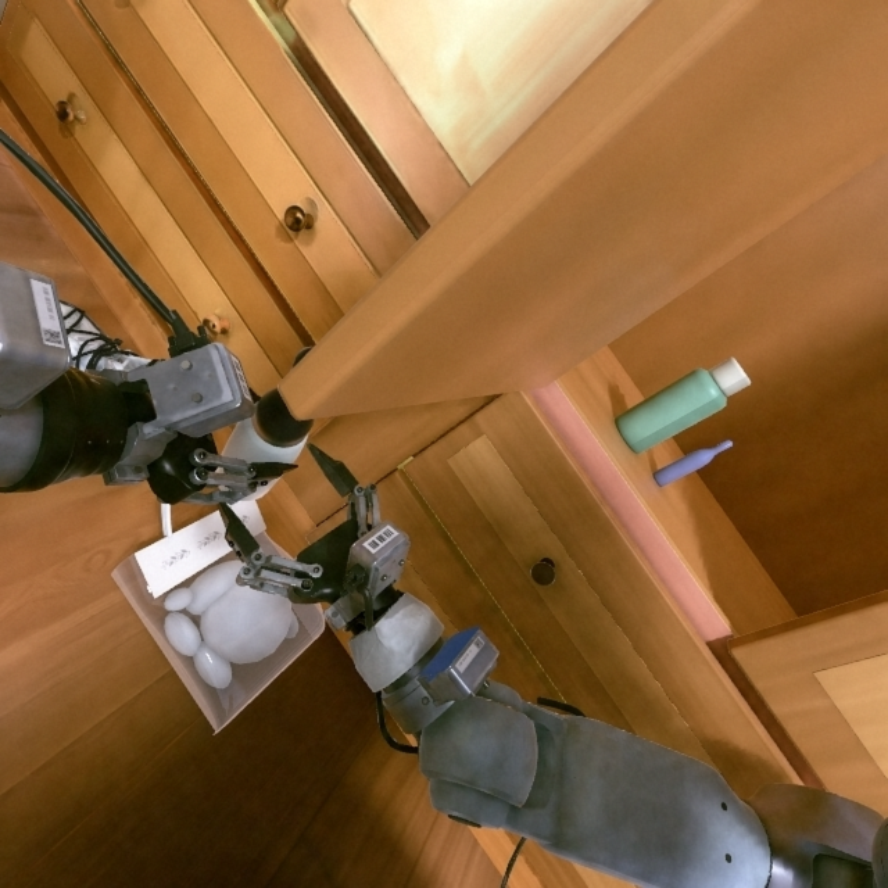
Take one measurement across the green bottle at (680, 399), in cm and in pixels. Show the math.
Real span ≈ 6.1 cm
Opposite edges: (671, 384), (695, 424)
Span in the image = √((695 - 671)² + (424 - 384)²) = 47 px
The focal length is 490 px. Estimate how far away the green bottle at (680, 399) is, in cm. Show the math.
Distance = focal length × real span / span in the image = 490 × 6.1 / 47 = 63.6 cm
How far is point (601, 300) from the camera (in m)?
0.313
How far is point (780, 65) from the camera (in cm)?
15.9
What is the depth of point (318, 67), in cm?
55.9
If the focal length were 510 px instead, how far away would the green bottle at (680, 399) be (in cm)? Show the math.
Distance = focal length × real span / span in the image = 510 × 6.1 / 47 = 66.2 cm
